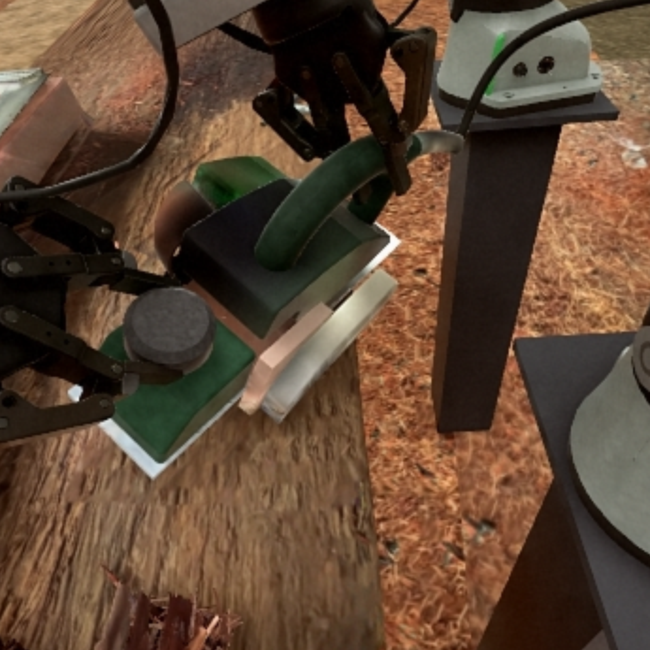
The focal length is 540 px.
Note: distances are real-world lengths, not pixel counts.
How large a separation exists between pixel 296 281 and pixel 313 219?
0.044 metres

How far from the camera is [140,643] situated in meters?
0.300

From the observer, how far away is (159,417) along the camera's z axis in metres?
0.348

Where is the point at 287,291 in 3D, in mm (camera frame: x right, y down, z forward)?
(-25, -23, 353)

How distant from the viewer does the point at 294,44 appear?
346 mm

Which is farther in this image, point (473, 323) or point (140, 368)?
point (473, 323)

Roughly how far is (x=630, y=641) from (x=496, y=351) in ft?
2.813

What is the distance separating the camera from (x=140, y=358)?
0.314 metres

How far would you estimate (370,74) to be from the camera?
0.340 metres

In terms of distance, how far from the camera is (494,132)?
30.20 inches

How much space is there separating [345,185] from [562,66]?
20.62 inches

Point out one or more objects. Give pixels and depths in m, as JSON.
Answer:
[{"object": "green electric hand planer", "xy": [281, 328], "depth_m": 0.399}]

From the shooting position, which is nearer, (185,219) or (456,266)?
(185,219)

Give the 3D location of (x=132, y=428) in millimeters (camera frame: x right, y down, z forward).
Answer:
(-126, 67, 357)

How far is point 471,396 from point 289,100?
98.1 centimetres

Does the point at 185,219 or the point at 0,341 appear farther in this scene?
the point at 185,219

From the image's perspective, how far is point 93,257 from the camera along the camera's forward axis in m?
0.300

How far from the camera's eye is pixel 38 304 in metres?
0.273
